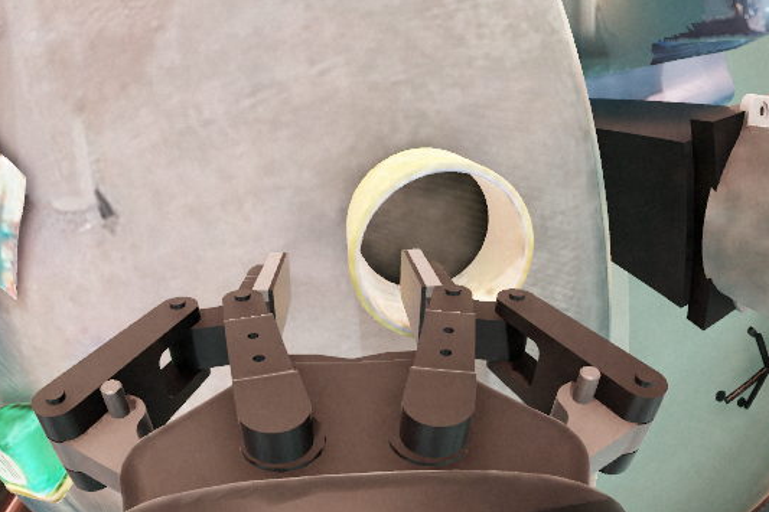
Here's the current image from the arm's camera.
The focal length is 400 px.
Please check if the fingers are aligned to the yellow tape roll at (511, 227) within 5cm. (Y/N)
N

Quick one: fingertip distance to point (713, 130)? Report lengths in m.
0.261m

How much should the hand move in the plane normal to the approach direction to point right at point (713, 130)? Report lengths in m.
Right: 0.248m, up: 0.069m

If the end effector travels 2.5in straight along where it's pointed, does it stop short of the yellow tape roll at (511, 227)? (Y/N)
N

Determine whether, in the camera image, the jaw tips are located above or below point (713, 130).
Below

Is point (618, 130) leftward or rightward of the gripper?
Right

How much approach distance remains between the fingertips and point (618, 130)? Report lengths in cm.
15.4cm

